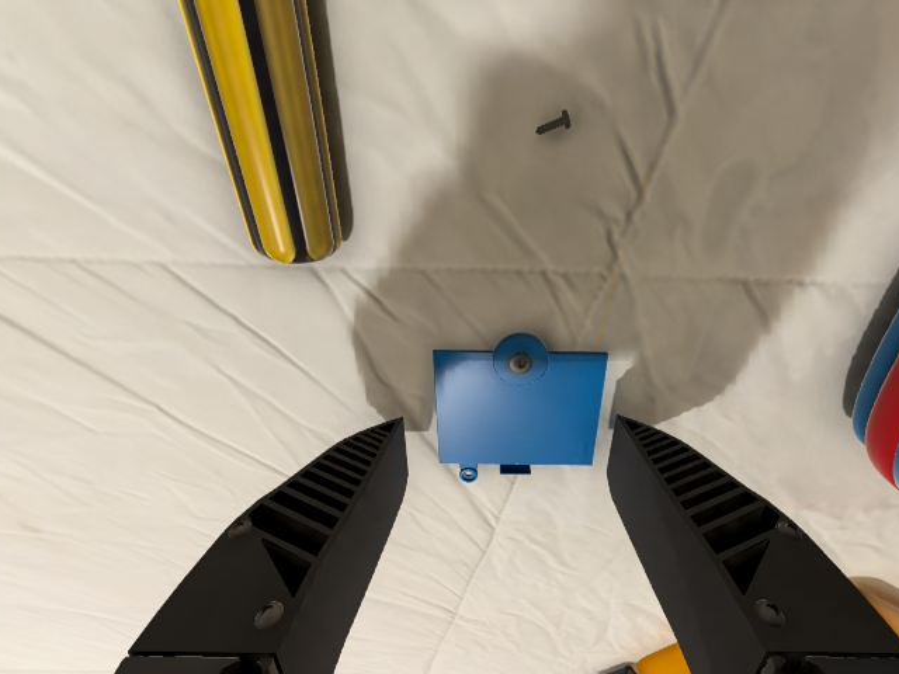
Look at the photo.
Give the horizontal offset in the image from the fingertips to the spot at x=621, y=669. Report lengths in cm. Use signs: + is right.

8.2

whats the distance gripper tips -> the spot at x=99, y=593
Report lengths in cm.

26.1

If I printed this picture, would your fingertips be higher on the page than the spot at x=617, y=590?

Yes.

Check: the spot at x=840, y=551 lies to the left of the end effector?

No.

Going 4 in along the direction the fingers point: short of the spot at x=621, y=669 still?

No.

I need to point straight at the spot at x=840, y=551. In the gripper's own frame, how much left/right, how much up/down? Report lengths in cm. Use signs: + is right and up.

[16.6, -8.5]

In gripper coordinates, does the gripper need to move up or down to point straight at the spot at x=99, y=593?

down

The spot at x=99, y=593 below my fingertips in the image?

Yes.

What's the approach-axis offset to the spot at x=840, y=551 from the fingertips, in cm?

1.9

